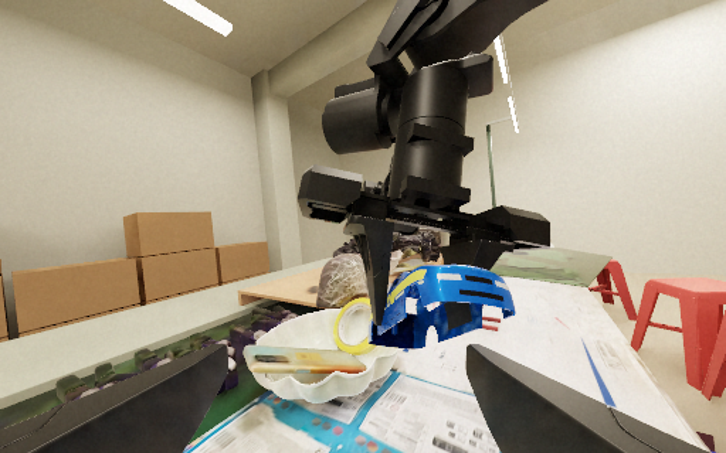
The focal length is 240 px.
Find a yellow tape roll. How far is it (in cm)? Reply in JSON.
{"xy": [366, 348], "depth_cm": 39.6}
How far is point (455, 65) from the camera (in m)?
0.189
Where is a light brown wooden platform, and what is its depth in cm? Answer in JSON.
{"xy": [304, 292], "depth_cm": 66.8}
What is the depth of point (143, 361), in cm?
43.9
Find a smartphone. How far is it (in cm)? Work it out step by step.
Location: (314, 360)
Opposite edges: (245, 359), (358, 359)
Apparent size = 358 − 245 = 113 px
Real size ≈ 16.1 cm
Distance = focal length × real size / apparent size = 240 × 16.1 / 113 = 34.2 cm
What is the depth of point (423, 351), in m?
0.402
